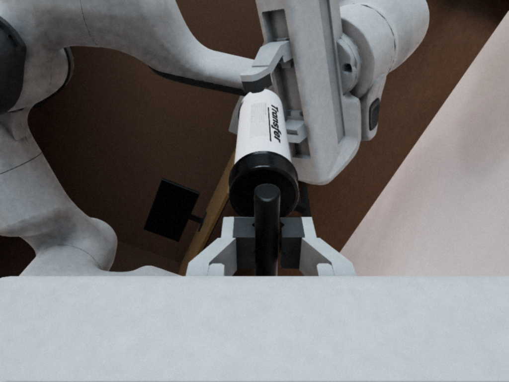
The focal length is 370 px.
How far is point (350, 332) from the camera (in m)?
0.11
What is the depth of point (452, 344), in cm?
10.3
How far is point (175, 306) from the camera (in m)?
0.11
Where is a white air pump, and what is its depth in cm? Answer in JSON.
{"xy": [264, 144], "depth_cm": 21.2}
